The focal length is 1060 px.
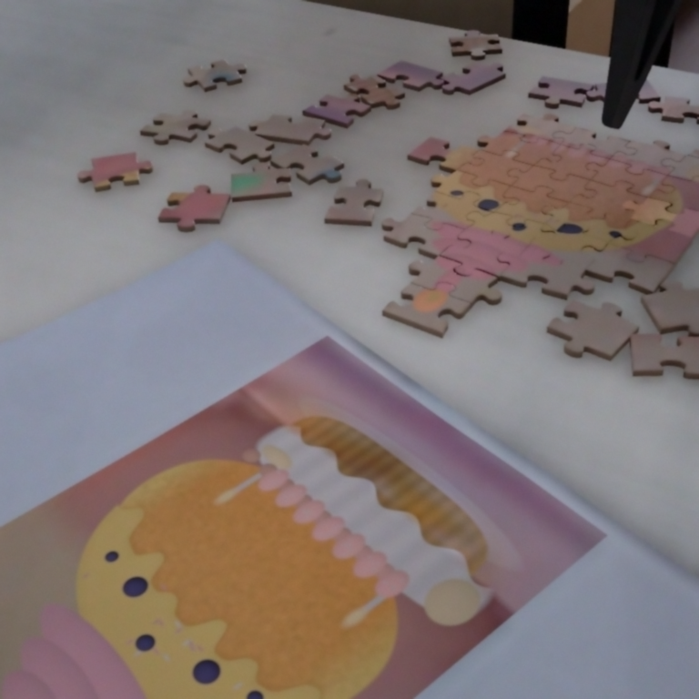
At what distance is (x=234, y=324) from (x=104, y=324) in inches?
1.44

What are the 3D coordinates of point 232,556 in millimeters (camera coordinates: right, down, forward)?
(-26, 45, 232)

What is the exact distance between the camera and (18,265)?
327 mm

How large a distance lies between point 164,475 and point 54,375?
0.050 metres

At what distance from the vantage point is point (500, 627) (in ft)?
0.698

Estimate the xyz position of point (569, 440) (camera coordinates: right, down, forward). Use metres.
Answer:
(0.053, 0.022, 0.257)

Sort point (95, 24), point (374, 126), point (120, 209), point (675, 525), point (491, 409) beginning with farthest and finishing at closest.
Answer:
point (95, 24) → point (374, 126) → point (120, 209) → point (491, 409) → point (675, 525)

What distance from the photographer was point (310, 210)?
13.50 inches

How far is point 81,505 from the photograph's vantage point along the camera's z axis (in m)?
0.246

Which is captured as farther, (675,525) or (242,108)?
(242,108)

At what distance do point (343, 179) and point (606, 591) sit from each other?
184 mm

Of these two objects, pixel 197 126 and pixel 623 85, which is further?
pixel 197 126

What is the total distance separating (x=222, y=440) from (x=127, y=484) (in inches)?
0.99

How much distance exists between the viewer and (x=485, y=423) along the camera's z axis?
263mm

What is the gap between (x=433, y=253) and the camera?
0.316 metres

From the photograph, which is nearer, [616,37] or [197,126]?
[616,37]

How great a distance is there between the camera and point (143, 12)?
0.480 metres

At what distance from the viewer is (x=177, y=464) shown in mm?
255

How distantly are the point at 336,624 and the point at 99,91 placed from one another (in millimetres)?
275

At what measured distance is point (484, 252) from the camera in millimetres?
315

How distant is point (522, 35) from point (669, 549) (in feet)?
2.712

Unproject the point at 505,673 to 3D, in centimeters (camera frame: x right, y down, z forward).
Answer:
(3.0, 6.3, 20.5)

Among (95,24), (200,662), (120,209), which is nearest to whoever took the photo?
(200,662)
